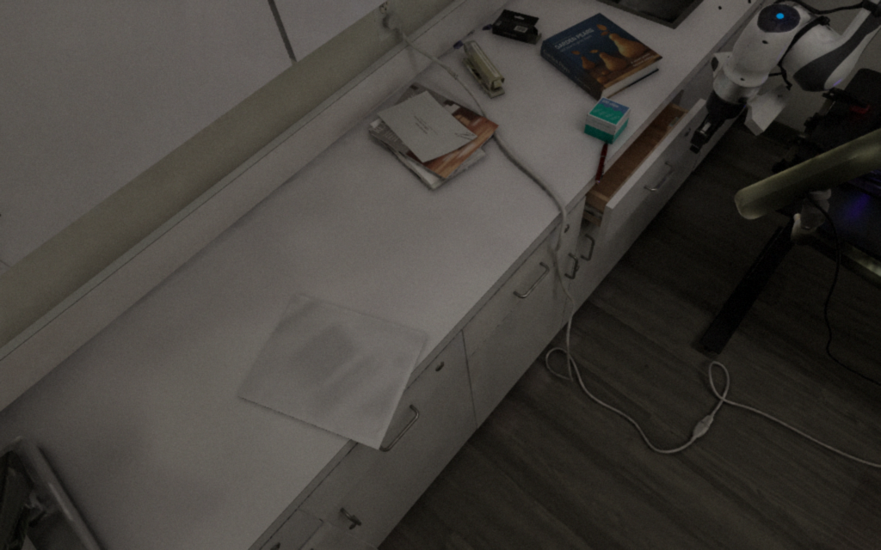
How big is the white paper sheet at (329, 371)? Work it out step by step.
Actual size: about 23.4 cm
Endpoints: (310, 423), (352, 312)
Apparent size = sqrt((352 - 310)^2 + (423 - 312)^2) = 119 px
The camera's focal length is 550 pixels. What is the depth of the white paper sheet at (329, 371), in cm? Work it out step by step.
Depth = focal length * actual size / apparent size = 550 * 23.4 / 119 = 108.2 cm
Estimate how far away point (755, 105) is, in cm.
112.6
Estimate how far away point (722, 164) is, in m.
2.326
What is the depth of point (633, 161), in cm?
145.9
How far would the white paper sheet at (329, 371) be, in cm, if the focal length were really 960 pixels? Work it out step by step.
Depth = focal length * actual size / apparent size = 960 * 23.4 / 119 = 188.8 cm
